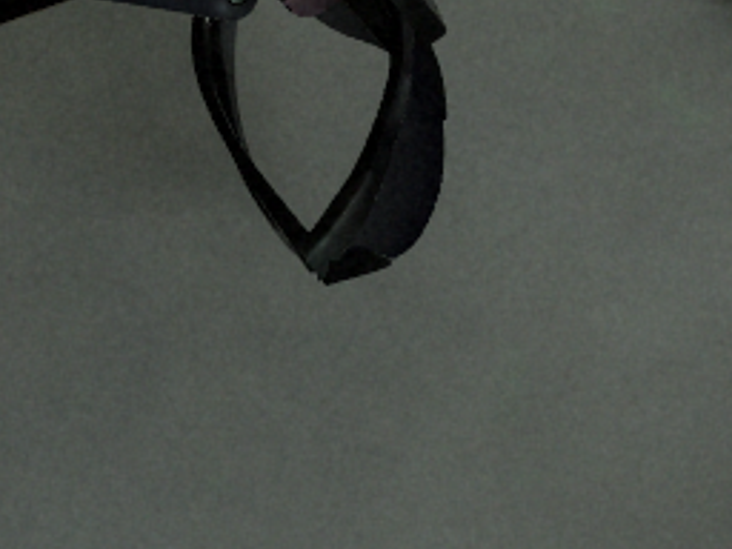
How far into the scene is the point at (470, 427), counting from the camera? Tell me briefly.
The camera sees the point at (470, 427) at a depth of 21.5 in.
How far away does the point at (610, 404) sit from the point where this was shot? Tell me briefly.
Relative to the camera, the point at (610, 404) sits at a depth of 21.6 in.
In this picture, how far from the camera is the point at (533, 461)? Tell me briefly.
From the viewpoint of this photo, the point at (533, 461) is 21.1 in away.
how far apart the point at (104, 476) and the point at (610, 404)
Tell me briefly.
Between the point at (104, 476) and the point at (610, 404), the distance is 5.1 in.
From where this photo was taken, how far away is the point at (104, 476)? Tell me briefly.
From the viewpoint of this photo, the point at (104, 476) is 21.5 in away.
